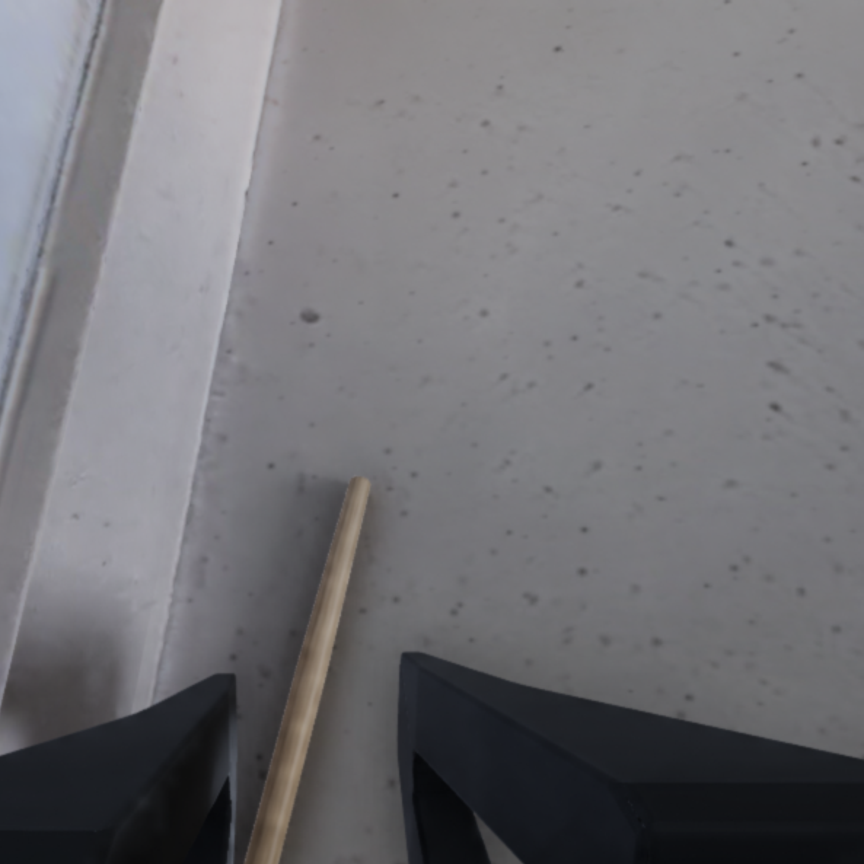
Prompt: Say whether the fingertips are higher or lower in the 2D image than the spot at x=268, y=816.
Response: The fingertips are higher in the 2D image.

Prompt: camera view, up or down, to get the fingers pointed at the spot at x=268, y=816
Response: To be aimed dead at the spot at x=268, y=816, I should move in my camera view down.

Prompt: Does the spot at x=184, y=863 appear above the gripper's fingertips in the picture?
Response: No.

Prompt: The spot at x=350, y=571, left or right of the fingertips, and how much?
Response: Measured sideways from the fingers, the position of the spot at x=350, y=571 is 0.6 centimetres right.

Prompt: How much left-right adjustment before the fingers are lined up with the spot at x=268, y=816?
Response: The left-right offset of the spot at x=268, y=816 with respect to the end effector is 0.6 centimetres left.

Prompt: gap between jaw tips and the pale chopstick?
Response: The distance separating the pale chopstick from the fingertips is 2.3 centimetres.

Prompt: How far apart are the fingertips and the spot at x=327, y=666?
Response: The Euclidean distance from the gripper fingertips to the spot at x=327, y=666 is 2.4 centimetres.

